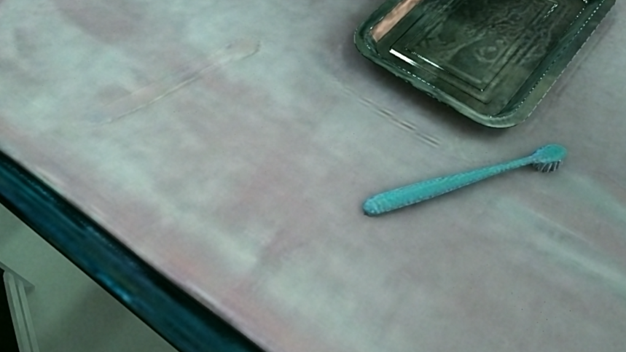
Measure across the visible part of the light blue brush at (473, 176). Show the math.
Real size ≈ 18.1 cm
Opposite edges: (363, 203), (566, 154)
Apparent size = sqrt((566 - 363)^2 + (203 - 154)^2) = 209 px
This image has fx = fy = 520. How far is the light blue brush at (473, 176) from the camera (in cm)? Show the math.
Depth = focal length * real size / apparent size = 520 * 18.1 / 209 = 45.0 cm
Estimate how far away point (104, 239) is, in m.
0.45
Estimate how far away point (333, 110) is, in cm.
50.8
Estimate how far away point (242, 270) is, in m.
0.42
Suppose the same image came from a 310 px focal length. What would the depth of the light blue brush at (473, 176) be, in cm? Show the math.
Depth = focal length * real size / apparent size = 310 * 18.1 / 209 = 26.8 cm
